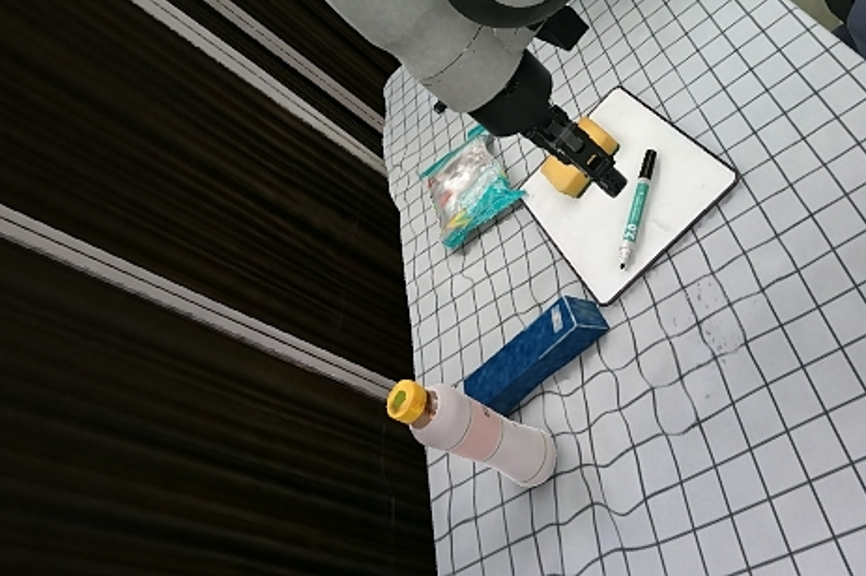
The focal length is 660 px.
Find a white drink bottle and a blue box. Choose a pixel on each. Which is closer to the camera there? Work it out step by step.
White drink bottle: at (528, 449), depth ≈ 72.0 cm
Blue box: at (492, 389), depth ≈ 80.6 cm
Depths: 72.0 < 80.6
Answer: white drink bottle
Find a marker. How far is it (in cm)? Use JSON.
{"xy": [636, 206], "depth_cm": 82.1}
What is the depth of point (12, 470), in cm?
62.4
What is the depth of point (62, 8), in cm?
113.4
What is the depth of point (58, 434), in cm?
66.9
